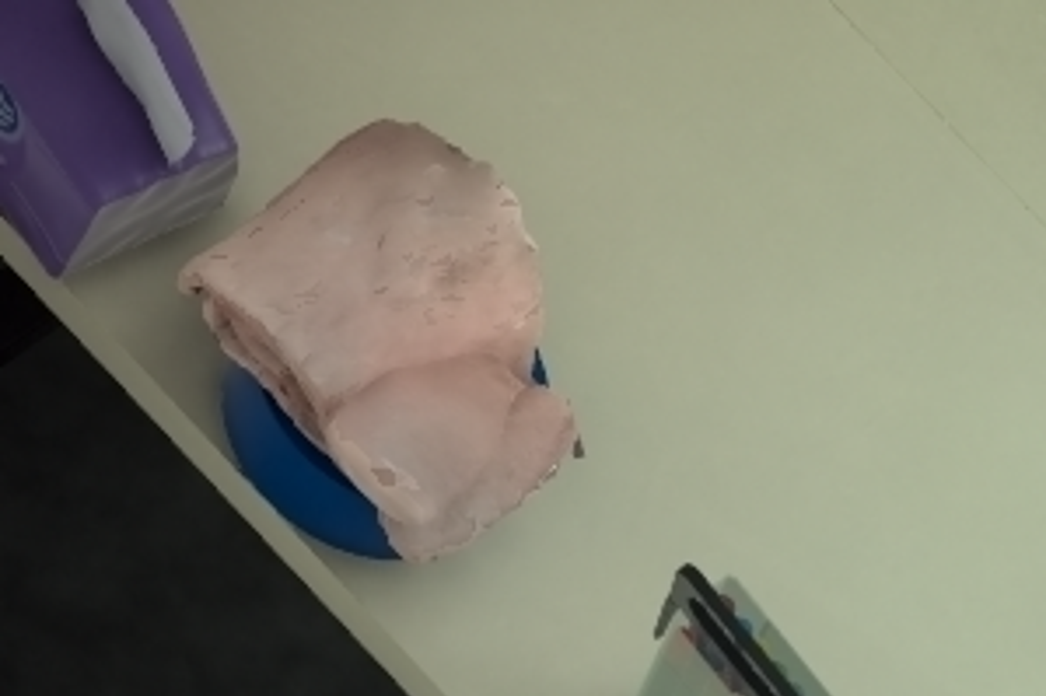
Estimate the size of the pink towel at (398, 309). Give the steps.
Actual size ≈ 14.8 cm
Opposite edges: (297, 182), (541, 488)
Size in pixels = √((541 − 297)² + (488 − 182)²) = 391 px
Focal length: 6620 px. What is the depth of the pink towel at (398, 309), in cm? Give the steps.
Depth = focal length × actual size ÷ size in pixels = 6620 × 14.8 ÷ 391 = 250.6 cm
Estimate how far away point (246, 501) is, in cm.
254.1
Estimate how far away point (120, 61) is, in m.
2.502
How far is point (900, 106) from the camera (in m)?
2.761
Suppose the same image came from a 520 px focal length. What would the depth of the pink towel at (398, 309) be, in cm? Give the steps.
Depth = focal length × actual size ÷ size in pixels = 520 × 14.8 ÷ 391 = 19.7 cm
